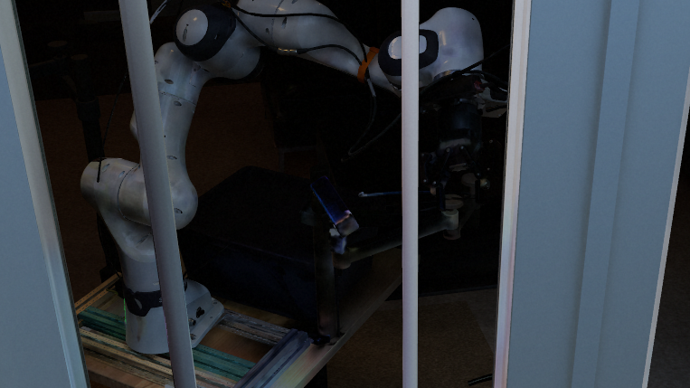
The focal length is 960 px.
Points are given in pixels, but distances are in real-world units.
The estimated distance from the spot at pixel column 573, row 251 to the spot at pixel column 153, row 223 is 0.62 m.
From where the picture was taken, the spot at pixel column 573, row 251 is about 1.45 m away.
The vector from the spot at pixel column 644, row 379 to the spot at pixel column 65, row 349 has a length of 0.93 m.
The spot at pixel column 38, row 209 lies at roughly 1.27 m from the camera.
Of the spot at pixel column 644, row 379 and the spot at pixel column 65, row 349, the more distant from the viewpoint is the spot at pixel column 644, row 379.
